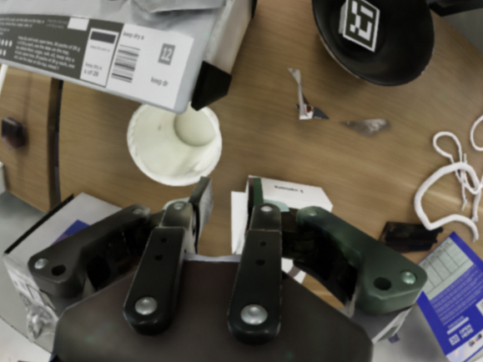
**vertical offset, wrist-cam image, gripper line to the black bowl @ (x=388, y=66)
Use centimeters. Use a full sentence.**
The gripper's vertical error to the black bowl @ (x=388, y=66), expressed in its own frame, is 10.4 cm up.

**what is distance of the black bowl @ (x=388, y=66) to the camera
Use centimeters. Use a full sentence.**
The estimated depth of the black bowl @ (x=388, y=66) from the camera is 26.8 cm.

**hey which is nearer the gripper tips, the spot at pixel (x=376, y=153) or the spot at pixel (x=43, y=112)? Use a full sentence.**
Looking at the spot at pixel (x=376, y=153) and the spot at pixel (x=43, y=112), the one closer to the robot's fingers is the spot at pixel (x=376, y=153).

**Quick one: is the black bowl @ (x=388, y=66) leftward of the tool tip? Answer yes or no.**
no

**Should you shift left or right to be lined up with the black-and-white marker block @ (x=364, y=15)? Use a full sentence.**
Relative to the gripper, the black-and-white marker block @ (x=364, y=15) is on the right.

**Report the distance the black-and-white marker block @ (x=364, y=15) lies ahead of the fingertips along the gripper's heading. Use centimeters. Use a full sentence.**
Moving straight along its axis, the tool tip reaches the level of the black-and-white marker block @ (x=364, y=15) after 16.0 cm.

**Say whether the arm needs to shift left or right to align with the spot at pixel (x=374, y=195). Use a full sentence.**
In this image, the spot at pixel (x=374, y=195) sits on the gripper's right.

